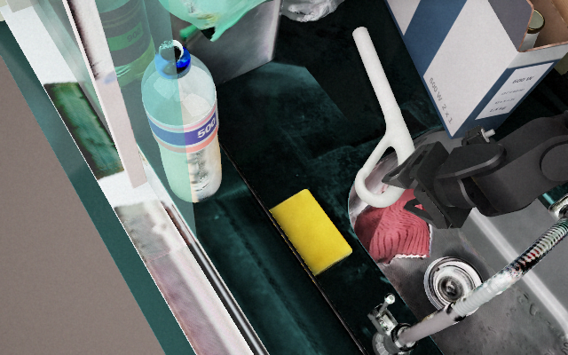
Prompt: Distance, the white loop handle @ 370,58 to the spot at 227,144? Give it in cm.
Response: About 27.9 centimetres

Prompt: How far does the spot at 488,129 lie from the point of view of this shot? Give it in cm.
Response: About 82.4 centimetres

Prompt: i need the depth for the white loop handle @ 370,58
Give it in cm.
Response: About 83.9 centimetres

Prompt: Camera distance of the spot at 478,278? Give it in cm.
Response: About 88.4 centimetres

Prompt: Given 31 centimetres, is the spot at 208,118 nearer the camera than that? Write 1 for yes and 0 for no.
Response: 0

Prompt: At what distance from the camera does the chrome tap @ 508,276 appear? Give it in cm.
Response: About 43.4 centimetres

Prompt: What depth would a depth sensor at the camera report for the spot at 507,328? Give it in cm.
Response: About 84.8 centimetres

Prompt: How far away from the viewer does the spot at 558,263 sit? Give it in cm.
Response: About 83.4 centimetres

